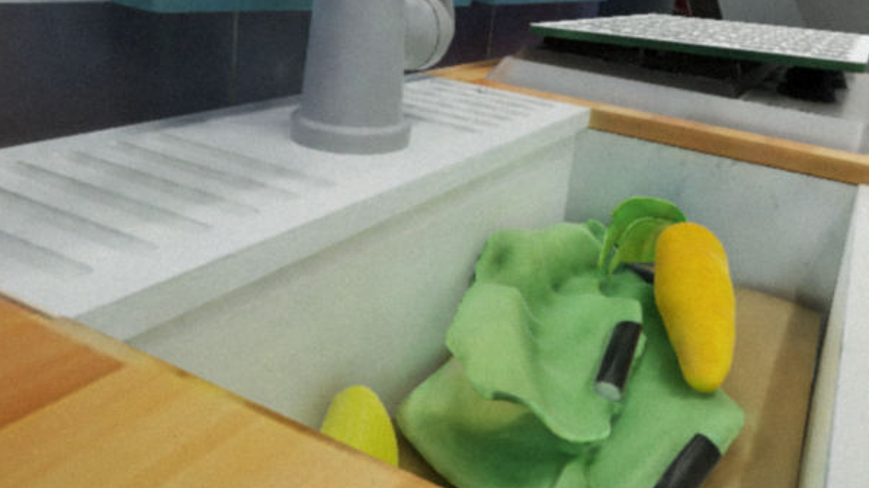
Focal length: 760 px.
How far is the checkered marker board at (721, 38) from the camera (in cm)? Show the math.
Physical span ≈ 19.7 cm
Opposite edges: (565, 21), (868, 55)
Apparent span = √((868 − 565)² + (55 − 21)²) = 305 px
Distance = focal length × physical span ÷ apparent span = 760 × 19.7 ÷ 305 = 49.1 cm
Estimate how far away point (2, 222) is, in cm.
20.0
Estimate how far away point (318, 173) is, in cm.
27.0
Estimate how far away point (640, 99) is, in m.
0.455
